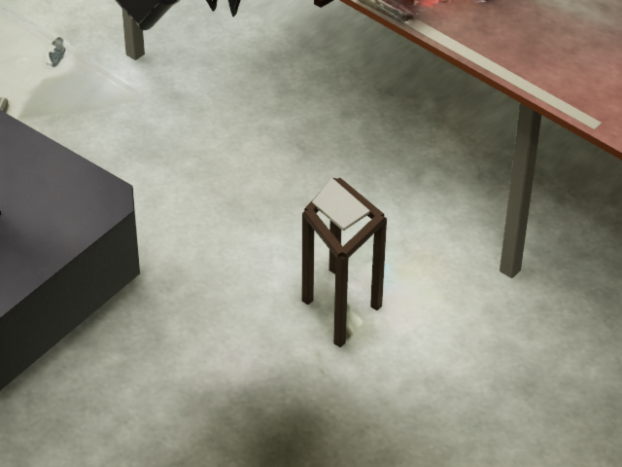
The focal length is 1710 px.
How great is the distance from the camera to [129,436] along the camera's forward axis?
3.803 meters

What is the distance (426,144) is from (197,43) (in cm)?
75.1

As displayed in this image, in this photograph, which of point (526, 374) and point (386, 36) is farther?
point (386, 36)

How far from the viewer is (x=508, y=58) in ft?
11.923

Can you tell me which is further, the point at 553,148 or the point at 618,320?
the point at 553,148

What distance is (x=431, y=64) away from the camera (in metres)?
4.744

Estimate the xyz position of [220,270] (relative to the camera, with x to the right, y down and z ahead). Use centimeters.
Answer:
(-22.1, 9.1, 417.0)

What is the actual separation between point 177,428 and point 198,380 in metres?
0.146

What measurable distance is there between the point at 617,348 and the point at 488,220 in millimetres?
507

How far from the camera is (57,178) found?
402.9 cm

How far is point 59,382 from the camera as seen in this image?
391.3 centimetres

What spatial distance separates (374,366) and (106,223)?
2.295ft

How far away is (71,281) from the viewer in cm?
387.1

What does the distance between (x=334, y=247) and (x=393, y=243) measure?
0.463 meters

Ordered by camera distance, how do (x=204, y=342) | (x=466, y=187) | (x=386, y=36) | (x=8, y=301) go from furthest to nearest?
(x=386, y=36) → (x=466, y=187) → (x=204, y=342) → (x=8, y=301)

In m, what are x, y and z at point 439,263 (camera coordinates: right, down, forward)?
(0.316, 0.073, 4.195)

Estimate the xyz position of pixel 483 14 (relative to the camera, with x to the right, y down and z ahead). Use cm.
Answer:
(37.7, -47.9, 374.4)

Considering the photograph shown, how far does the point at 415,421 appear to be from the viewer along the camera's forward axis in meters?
3.839

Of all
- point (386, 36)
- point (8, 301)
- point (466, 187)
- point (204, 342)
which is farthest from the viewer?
point (386, 36)

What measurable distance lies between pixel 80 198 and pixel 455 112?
1.140 metres

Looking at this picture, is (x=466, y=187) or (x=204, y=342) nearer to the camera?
(x=204, y=342)

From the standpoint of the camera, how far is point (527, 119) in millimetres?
3809

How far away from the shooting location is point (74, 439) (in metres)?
3.796
